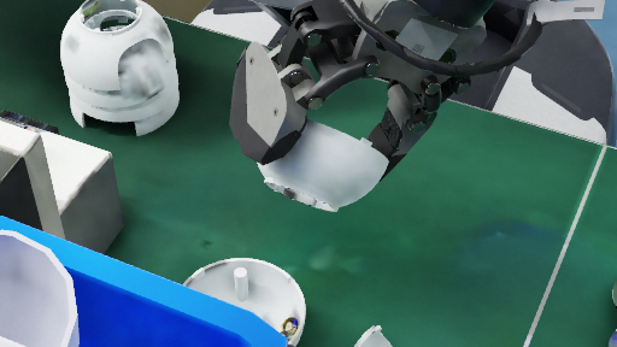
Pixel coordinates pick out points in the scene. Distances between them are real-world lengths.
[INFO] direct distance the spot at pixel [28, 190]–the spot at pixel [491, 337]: 28.2 centimeters.
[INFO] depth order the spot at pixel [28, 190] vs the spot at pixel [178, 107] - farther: The spot at pixel [178, 107].
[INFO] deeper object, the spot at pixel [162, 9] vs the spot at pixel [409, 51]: The spot at pixel [162, 9].
